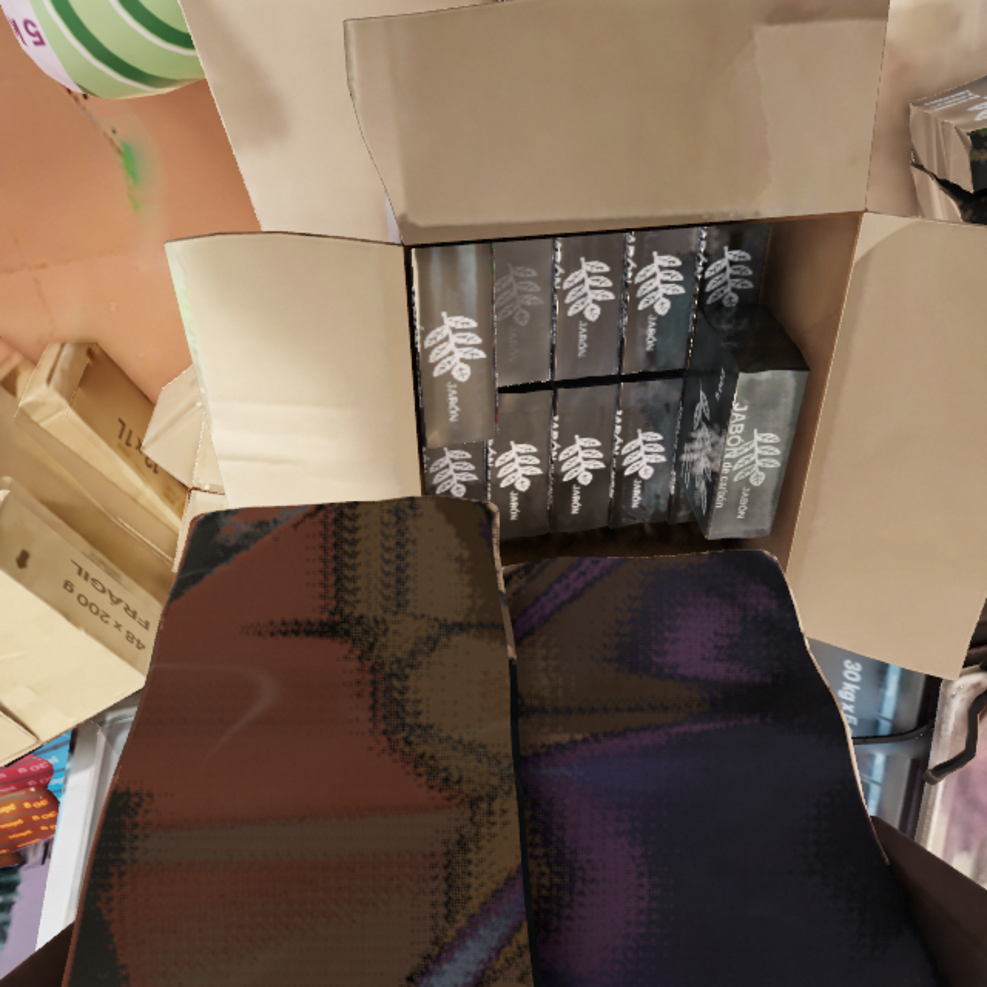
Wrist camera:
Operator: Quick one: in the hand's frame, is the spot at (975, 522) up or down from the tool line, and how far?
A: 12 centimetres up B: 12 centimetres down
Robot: B
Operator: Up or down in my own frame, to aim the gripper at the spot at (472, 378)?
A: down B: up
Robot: A
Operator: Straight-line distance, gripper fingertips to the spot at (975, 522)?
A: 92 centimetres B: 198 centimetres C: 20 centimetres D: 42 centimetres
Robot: D
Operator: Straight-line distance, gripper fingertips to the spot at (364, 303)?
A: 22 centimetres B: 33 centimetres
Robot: B
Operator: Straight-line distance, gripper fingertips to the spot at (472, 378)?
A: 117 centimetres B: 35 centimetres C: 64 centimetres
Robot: B
